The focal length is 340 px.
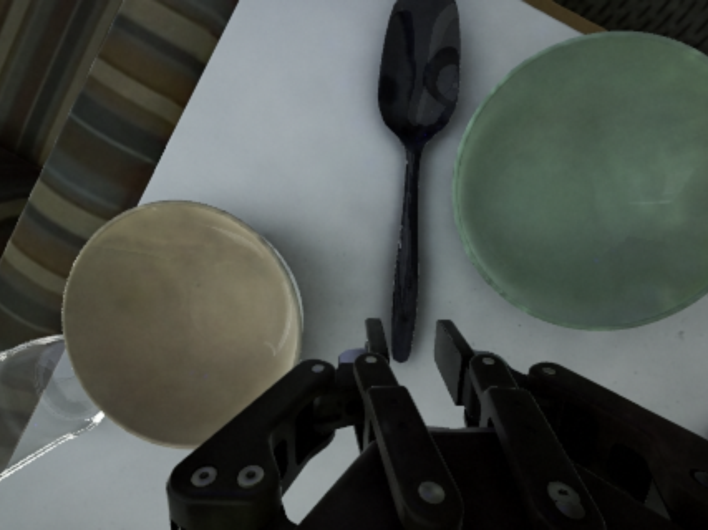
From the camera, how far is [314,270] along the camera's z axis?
0.879ft

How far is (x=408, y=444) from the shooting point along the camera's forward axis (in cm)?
7.7

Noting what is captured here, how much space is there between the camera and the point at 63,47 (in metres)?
0.523

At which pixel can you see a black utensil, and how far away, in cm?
(426,42), 22.8 cm

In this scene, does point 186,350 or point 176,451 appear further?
point 176,451

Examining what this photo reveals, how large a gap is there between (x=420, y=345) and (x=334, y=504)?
20.2 centimetres

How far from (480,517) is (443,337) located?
87 mm

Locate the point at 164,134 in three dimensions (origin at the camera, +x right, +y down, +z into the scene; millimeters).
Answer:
(-181, -125, 330)

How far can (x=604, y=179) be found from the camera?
0.235 m

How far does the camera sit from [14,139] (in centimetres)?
54.5

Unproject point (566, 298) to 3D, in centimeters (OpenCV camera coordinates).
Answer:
(13.1, 2.1, 21.2)

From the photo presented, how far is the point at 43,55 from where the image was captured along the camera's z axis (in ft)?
1.729

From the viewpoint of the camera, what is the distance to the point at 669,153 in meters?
0.204

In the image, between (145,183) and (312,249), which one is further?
(145,183)

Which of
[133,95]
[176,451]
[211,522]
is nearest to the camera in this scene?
[211,522]

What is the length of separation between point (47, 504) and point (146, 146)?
33.7 centimetres

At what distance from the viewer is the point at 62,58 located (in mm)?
524

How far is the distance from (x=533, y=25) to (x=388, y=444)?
288 mm

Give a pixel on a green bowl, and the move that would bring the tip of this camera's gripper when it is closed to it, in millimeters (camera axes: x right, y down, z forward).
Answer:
(629, 224), offset (155, -61, 59)

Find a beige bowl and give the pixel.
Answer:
(179, 320)
